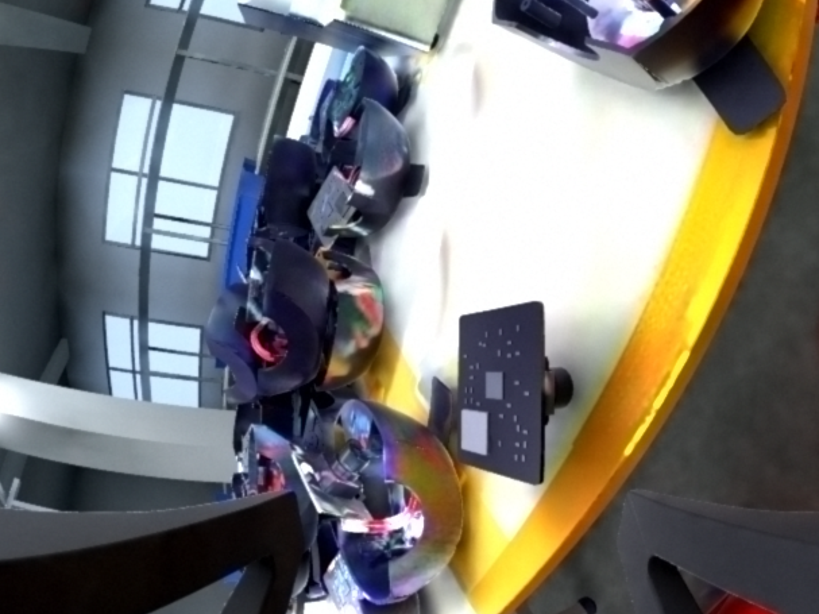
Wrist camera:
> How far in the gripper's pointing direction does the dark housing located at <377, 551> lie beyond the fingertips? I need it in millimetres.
122
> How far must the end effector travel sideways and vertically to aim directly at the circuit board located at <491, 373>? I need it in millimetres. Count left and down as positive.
-9, -16
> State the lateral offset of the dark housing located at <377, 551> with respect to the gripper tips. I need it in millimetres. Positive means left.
+46
